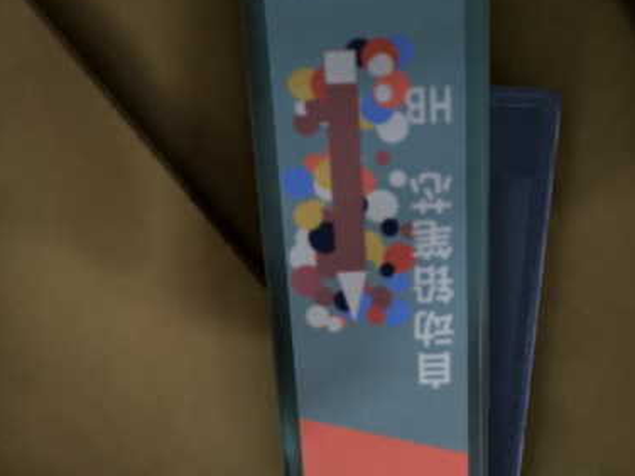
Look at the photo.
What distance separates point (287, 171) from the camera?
That's 0.098 metres.
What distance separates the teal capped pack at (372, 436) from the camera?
That's 0.105 metres.
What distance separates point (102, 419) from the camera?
That's 0.127 metres.
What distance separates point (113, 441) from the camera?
That's 0.127 metres.
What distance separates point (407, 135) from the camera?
That's 0.096 metres.
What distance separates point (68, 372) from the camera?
That's 0.125 metres.
